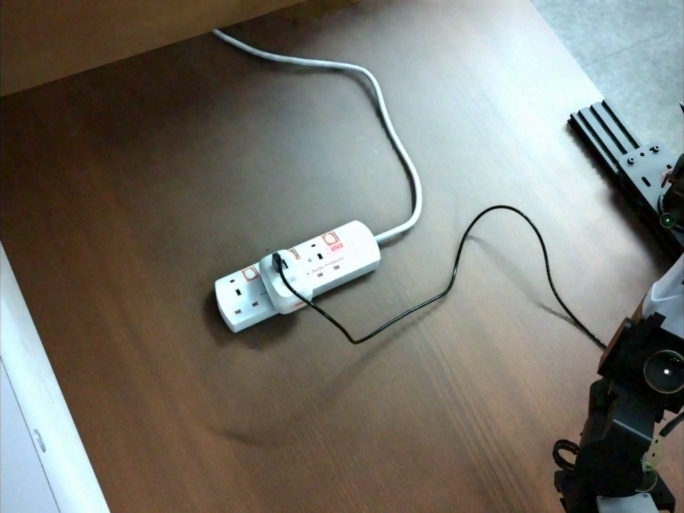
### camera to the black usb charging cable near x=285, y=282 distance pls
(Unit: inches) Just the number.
38.1

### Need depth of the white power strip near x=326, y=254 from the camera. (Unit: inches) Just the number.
43.5

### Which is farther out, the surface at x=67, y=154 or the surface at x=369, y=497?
surface at x=67, y=154

